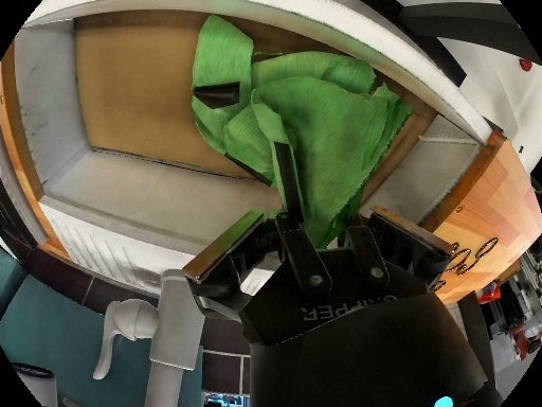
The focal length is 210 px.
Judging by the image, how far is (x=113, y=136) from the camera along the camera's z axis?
16.9 cm

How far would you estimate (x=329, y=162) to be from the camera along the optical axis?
0.352ft

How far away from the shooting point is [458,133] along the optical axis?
0.107 metres

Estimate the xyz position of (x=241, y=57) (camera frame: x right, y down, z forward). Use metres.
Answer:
(-0.018, -0.091, 0.109)

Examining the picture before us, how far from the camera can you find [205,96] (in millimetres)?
131

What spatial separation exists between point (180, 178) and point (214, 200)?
0.044 meters

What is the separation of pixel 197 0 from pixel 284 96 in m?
0.072

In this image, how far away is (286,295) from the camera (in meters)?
0.075

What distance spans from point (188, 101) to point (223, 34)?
0.216ft

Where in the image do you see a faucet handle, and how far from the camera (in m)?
(127,313), 0.114 m

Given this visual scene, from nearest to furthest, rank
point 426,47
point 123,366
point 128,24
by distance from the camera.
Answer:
point 128,24
point 123,366
point 426,47

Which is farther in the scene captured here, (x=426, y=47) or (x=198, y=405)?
(x=426, y=47)

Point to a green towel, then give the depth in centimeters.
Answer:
(319,157), 11.1 centimeters

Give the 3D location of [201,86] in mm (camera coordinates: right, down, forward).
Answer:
(-49, -82, 127)

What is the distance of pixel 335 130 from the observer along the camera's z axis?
0.337 ft

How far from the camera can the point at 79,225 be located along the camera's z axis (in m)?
0.123

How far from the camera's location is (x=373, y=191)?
207 mm

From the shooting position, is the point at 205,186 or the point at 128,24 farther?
the point at 205,186

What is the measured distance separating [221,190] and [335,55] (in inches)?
5.96
